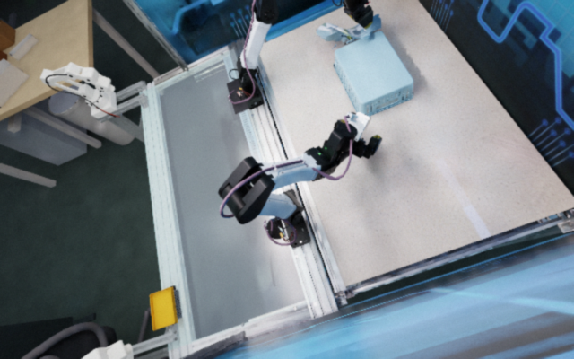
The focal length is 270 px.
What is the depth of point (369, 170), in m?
0.956
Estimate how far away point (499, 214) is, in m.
0.814
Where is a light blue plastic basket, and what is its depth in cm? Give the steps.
Location: (377, 56)
Edges: (356, 40), (390, 107)
Size in the image = sqrt((390 - 356)**2 + (107 - 40)**2) = 75 px
Actual size ~ 29.2 cm
Distance from the camera = focal length * actual size / size in the image = 270 * 29.2 / 75 = 105.1 cm
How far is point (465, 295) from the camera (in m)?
0.382
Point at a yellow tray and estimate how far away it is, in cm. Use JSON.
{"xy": [164, 311], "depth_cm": 92.8}
